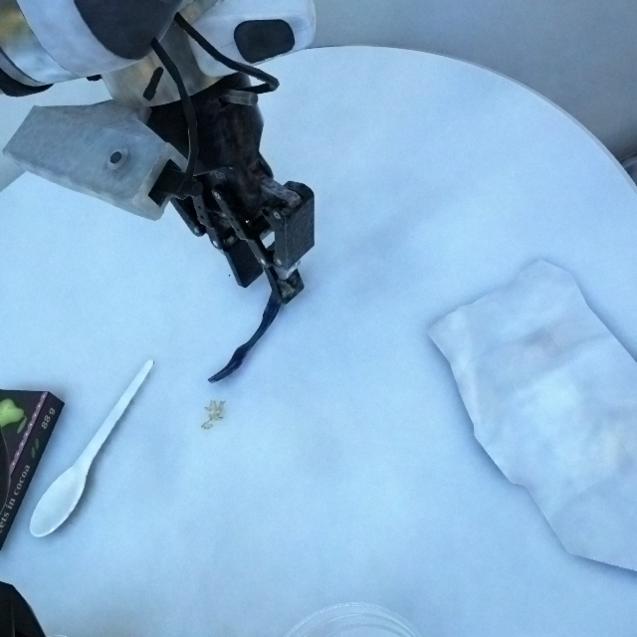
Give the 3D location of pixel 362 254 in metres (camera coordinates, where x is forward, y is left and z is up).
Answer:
(0.665, -0.032, 0.047)

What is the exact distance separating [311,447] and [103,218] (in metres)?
0.347

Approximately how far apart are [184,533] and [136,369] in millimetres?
153

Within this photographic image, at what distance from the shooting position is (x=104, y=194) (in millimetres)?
479

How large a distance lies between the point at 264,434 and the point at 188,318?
5.40 inches

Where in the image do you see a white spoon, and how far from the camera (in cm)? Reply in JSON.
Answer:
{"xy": [41, 524], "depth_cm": 64.7}

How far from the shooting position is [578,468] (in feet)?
1.624

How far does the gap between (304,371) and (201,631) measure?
181mm

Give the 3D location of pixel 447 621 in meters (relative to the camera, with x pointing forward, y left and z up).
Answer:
(0.493, -0.069, -0.163)

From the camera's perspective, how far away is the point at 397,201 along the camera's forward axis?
67.8 centimetres

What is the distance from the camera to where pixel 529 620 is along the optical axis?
0.475 meters

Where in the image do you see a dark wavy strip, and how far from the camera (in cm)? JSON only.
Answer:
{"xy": [244, 348], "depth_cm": 66.1}

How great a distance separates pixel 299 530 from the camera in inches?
22.17

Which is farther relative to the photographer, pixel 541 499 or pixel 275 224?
pixel 275 224

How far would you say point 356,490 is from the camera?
1.840 ft

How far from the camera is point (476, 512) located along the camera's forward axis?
0.520m

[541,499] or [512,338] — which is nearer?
[541,499]

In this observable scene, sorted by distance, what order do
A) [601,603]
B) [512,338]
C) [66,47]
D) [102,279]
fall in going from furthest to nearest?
1. [102,279]
2. [512,338]
3. [601,603]
4. [66,47]

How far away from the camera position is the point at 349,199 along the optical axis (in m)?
0.701
